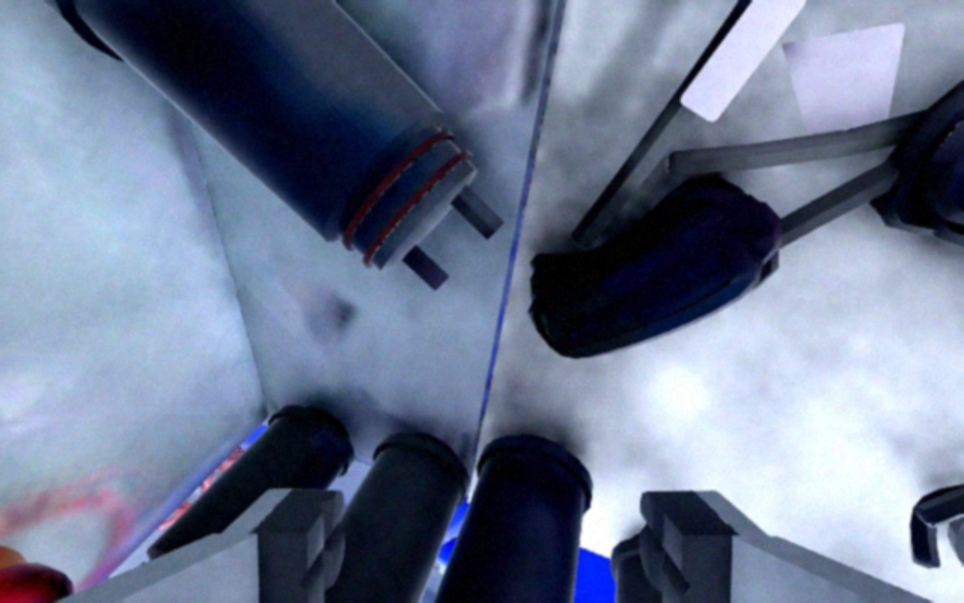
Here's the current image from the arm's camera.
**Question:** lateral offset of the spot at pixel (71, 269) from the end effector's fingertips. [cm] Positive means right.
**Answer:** -11.6

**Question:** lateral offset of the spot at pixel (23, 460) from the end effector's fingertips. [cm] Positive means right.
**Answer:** -13.1

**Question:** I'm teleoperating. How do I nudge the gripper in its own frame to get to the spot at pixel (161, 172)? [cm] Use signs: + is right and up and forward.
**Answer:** (-10.3, +8.6, +4.2)

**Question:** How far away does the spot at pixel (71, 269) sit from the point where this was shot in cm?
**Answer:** 10.8

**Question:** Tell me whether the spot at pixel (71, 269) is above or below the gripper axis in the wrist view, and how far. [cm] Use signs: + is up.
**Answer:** +5.5

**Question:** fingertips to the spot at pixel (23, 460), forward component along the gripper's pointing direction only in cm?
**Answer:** 2.4

